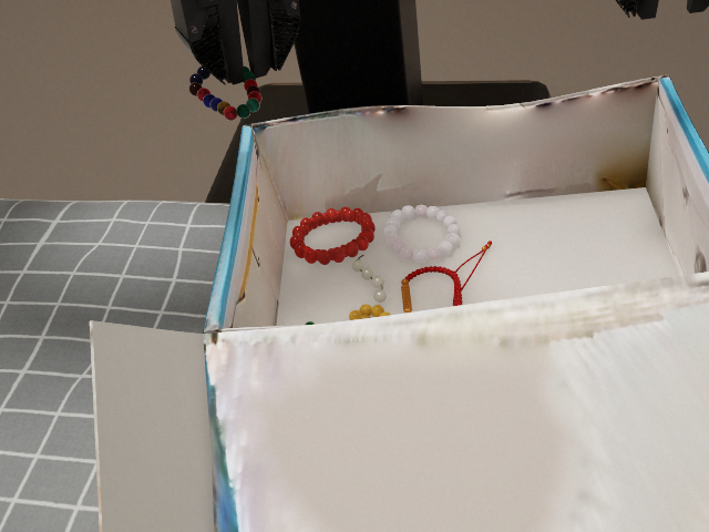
Q: camera to the white bead jewellery at (381, 294) distance pls
Round it. Write numbers in words.
A: sixty-three centimetres
Q: Find the distance between the point at (687, 529) and the camera. Round it. Write numbers in words.
A: forty-two centimetres
Q: Say the depth of the red bead bracelet at (316, 218). Round it. Write numbers in words.
A: seventy-one centimetres
Q: how about the red cord bracelet at (406, 308), is it farther than 100 centimetres from the camera
Yes or no?
A: no
Q: Next, the distance between the red cord bracelet at (406, 308) and the red bead bracelet at (316, 218). Round it. Write numbers in words.
A: fifteen centimetres
Q: Range to the pale bead bracelet at (451, 225)? Round it. Write numbers in words.
A: sixty-eight centimetres
Q: The multicolour bead bracelet at (242, 111) — depth? Round it. Write numbers in words.
A: fifty-three centimetres
